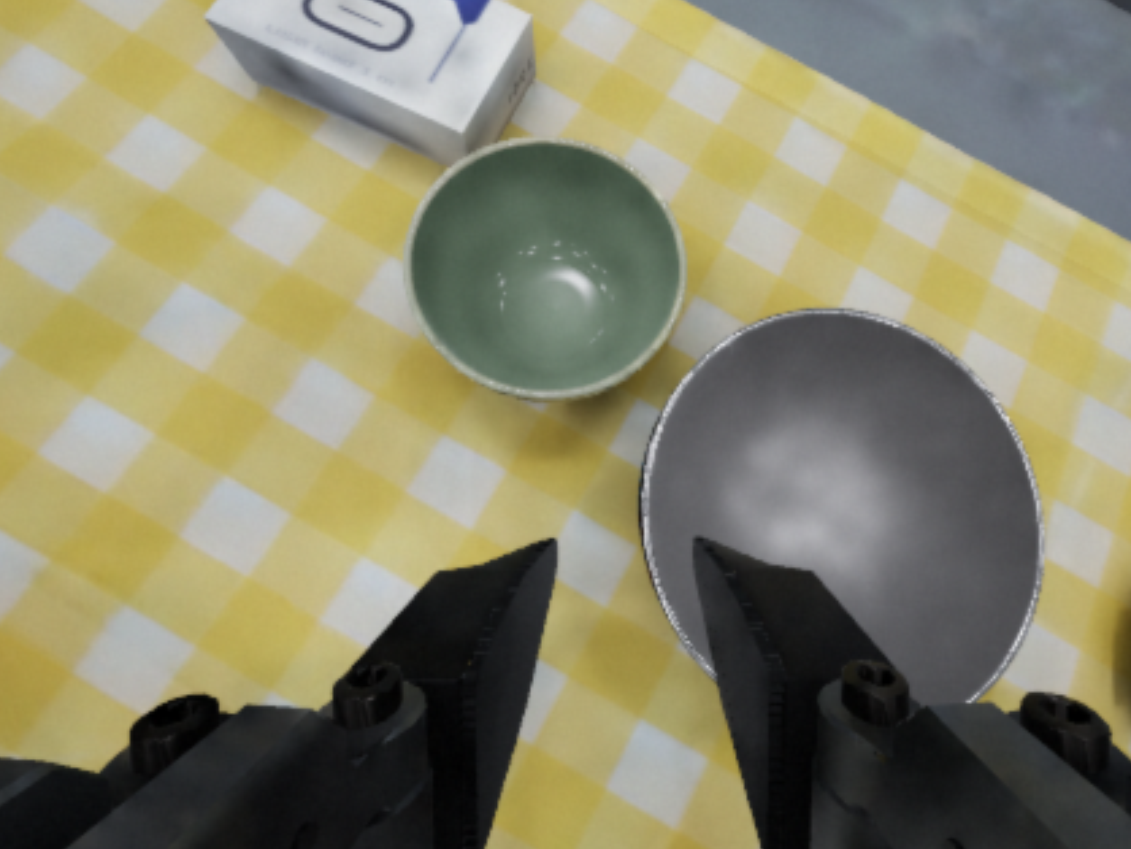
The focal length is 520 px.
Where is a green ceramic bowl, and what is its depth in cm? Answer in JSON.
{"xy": [523, 282], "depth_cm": 21.8}
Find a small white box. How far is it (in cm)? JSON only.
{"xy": [396, 77], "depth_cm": 20.1}
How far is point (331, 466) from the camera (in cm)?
20.0
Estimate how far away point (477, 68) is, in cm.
20.6
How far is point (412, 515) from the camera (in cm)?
20.0
